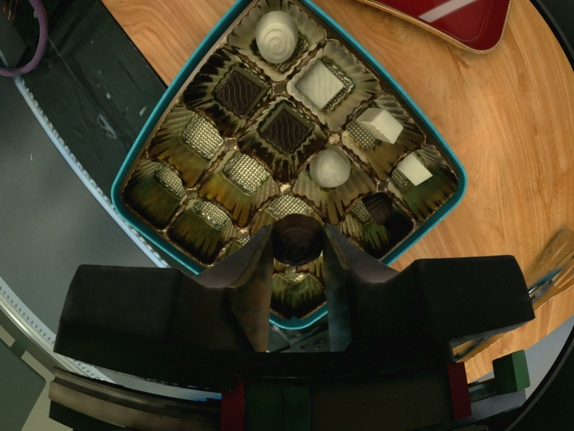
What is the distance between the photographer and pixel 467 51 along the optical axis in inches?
6.72

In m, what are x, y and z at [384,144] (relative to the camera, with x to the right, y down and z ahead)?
(0.071, -0.052, 0.197)

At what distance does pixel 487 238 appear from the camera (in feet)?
0.812

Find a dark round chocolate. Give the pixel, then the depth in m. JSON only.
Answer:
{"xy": [305, 248], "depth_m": 0.139}

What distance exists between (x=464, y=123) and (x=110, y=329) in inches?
10.09

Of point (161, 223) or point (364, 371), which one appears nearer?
point (364, 371)

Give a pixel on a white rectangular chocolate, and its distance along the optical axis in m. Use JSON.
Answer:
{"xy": [369, 120], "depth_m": 0.168}

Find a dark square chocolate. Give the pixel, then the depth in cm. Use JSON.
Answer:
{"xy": [281, 128], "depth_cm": 18.8}

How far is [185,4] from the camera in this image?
16.5 cm

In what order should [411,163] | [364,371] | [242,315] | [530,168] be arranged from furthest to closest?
[530,168]
[411,163]
[242,315]
[364,371]

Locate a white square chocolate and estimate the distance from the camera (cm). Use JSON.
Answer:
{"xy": [317, 90], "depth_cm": 17.5}

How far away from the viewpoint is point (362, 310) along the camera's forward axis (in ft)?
0.232

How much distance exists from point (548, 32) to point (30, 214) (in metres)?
0.588

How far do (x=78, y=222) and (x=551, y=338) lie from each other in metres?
0.811

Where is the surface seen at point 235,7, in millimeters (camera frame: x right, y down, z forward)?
(-27, -109, 121)

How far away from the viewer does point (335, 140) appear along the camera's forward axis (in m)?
0.160

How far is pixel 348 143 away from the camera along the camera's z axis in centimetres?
18.1

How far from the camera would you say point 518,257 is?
25.8cm

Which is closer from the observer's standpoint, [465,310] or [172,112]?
[465,310]

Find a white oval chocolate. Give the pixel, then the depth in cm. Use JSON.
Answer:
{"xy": [276, 24], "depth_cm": 14.0}

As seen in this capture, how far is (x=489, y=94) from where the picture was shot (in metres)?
0.184

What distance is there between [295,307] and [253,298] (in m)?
0.161
